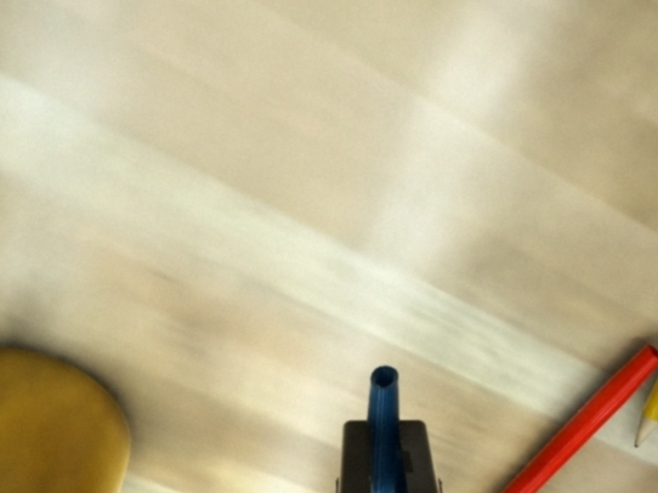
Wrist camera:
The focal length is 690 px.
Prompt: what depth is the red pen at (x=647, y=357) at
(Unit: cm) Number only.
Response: 22.7

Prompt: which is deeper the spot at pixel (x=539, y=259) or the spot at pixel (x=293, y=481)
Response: spot at pixel (x=293, y=481)

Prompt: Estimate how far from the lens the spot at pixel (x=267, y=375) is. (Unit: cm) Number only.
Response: 24.6

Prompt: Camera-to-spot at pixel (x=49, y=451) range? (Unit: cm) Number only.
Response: 21.1

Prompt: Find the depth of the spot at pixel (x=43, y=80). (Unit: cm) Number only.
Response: 19.4

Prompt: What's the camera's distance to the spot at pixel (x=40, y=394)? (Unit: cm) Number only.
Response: 22.5

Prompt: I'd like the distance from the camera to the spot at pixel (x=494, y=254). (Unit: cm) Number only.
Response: 21.9

